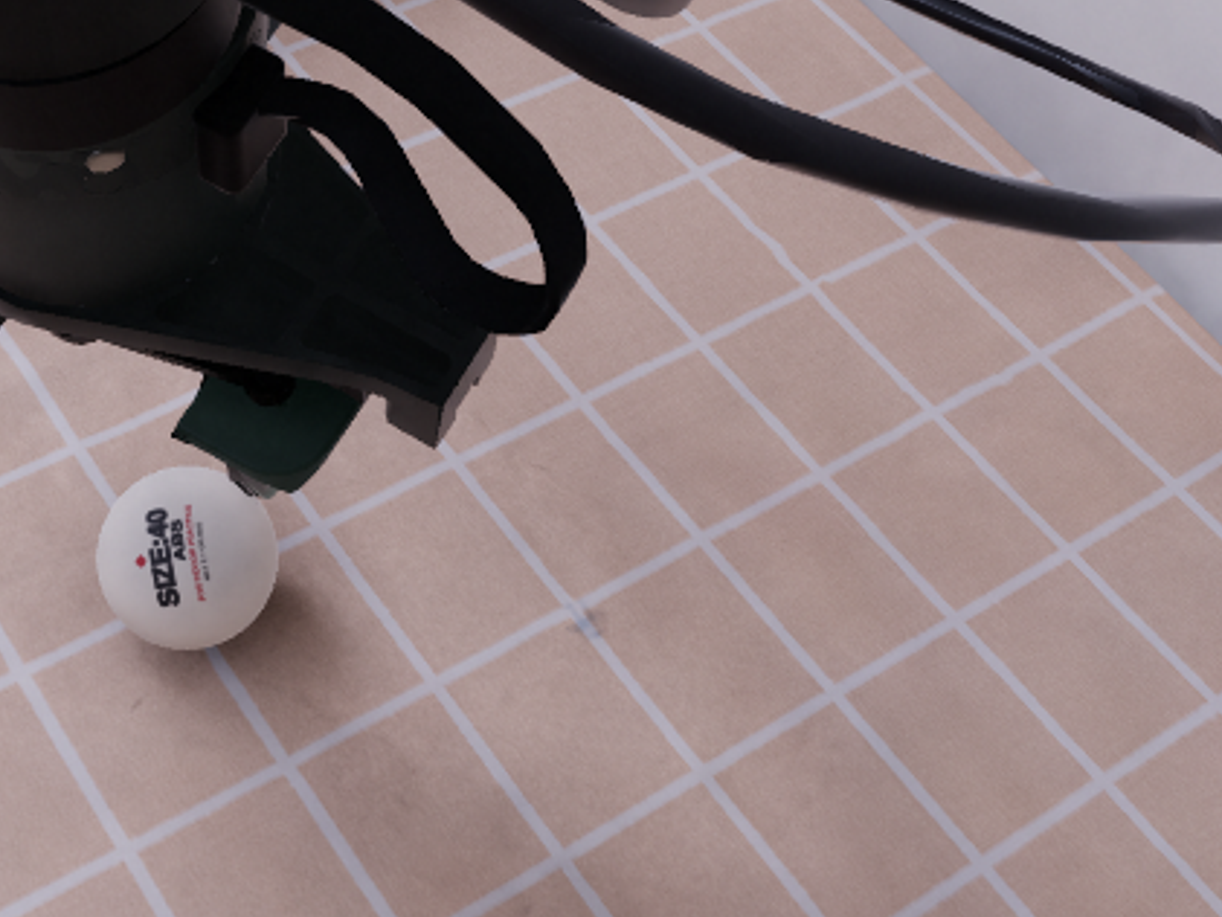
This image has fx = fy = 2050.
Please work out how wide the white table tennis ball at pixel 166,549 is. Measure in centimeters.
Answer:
3.9 cm
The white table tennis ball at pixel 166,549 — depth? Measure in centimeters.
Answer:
43.6 cm
